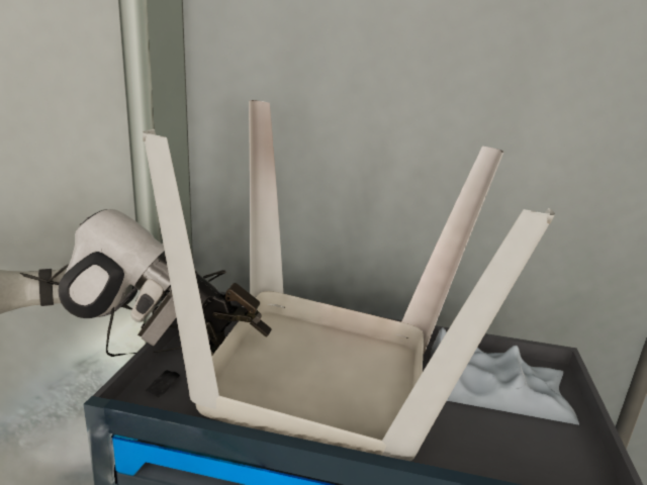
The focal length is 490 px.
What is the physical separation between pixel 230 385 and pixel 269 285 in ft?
0.863

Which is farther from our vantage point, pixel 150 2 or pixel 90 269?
pixel 150 2

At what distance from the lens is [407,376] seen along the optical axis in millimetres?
892

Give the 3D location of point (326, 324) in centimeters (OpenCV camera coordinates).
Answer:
(0.5, 16.9, 100.9)

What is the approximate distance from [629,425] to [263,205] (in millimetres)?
1271

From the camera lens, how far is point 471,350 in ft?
1.907

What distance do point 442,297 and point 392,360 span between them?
0.151m

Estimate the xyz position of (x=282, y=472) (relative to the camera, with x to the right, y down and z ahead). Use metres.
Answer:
(-0.058, 0.327, 0.701)

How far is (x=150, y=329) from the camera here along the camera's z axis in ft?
2.588

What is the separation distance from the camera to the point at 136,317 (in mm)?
799

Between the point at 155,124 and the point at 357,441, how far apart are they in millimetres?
744

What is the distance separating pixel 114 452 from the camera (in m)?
0.750

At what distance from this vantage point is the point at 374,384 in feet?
2.807

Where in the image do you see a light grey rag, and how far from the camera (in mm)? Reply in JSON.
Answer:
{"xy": [522, 387], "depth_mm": 826}

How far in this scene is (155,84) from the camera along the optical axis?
1004mm

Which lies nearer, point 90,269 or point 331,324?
point 90,269

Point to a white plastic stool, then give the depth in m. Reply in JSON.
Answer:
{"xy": [355, 355], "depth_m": 0.927}

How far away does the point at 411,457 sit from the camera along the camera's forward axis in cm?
67.9

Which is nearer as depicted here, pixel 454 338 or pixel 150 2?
pixel 454 338

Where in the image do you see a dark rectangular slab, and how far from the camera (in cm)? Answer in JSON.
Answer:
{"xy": [167, 376], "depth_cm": 84.6}
